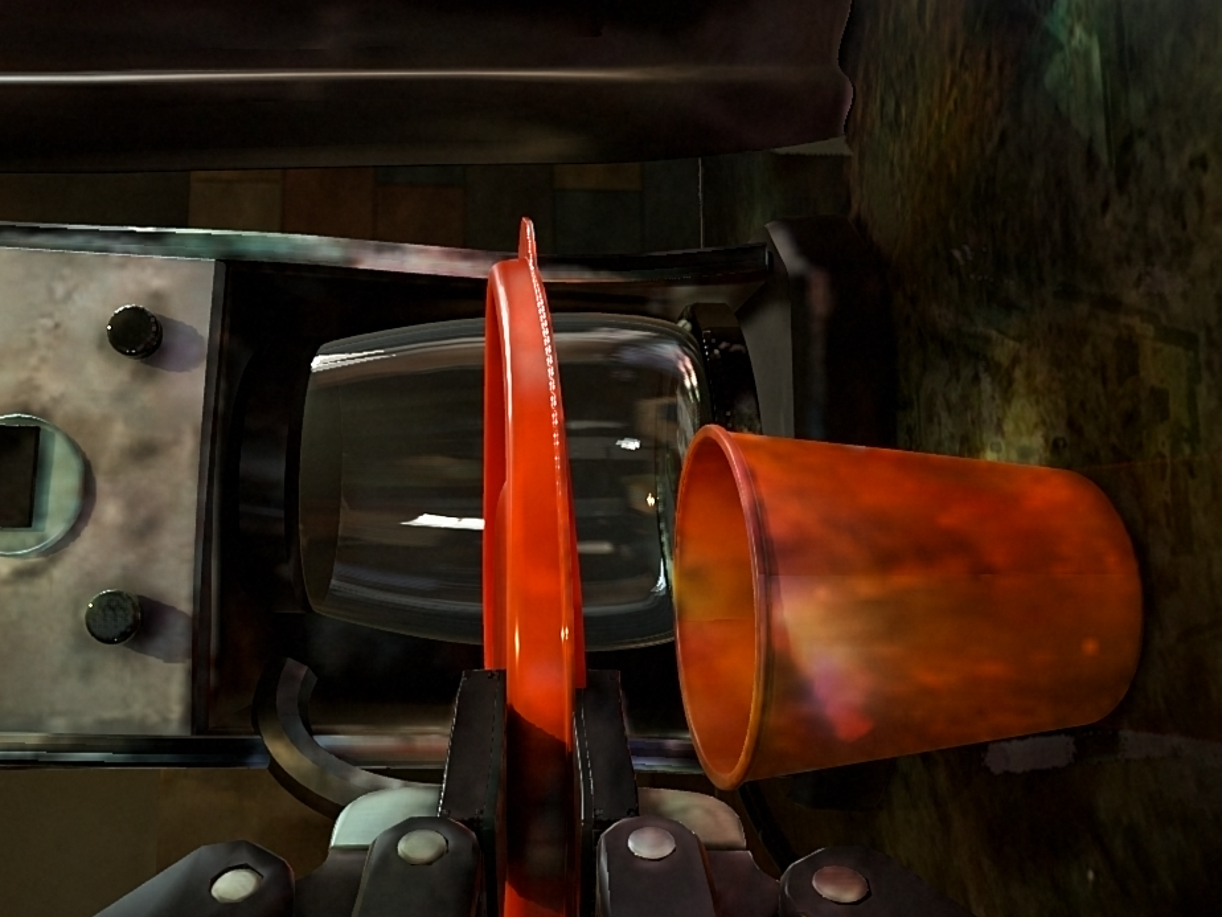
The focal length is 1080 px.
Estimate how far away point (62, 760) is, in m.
0.327
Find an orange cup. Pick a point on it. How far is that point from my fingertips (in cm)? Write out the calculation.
Where the fingertips would meet: at (539, 729), depth ~ 15.9 cm
Orange cup: at (1025, 594), depth ~ 21.2 cm
Ahead = object depth - fingertip depth = 21.2 - 15.9 = 5.3 cm
Right of the fingertips ~ 9.5 cm
Down from the fingertips ~ -1.1 cm
Distance = sqrt(ahead**2 + right**2 + down**2) = sqrt(5.3**2 + 9.5**2 + (-1.1)**2) = 10.9 cm
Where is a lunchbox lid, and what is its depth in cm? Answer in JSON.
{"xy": [530, 574], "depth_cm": 15.2}
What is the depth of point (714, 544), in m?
0.276
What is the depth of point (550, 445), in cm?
16.9
